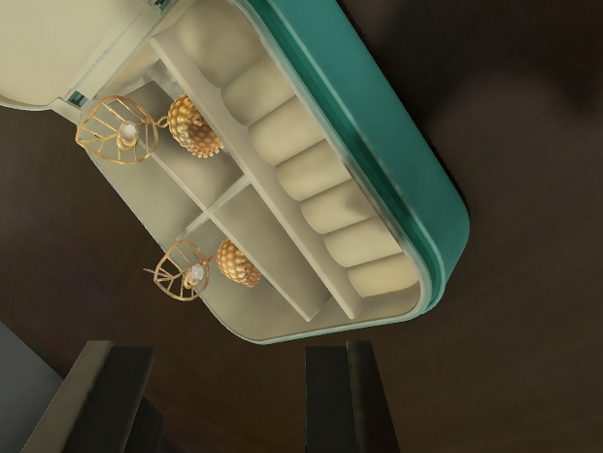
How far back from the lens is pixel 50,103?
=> 0.175 meters
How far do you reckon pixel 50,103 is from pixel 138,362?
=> 0.105 meters
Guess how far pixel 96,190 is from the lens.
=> 0.259 meters
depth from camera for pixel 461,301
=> 0.175 meters
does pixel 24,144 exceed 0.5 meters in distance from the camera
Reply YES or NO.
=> NO
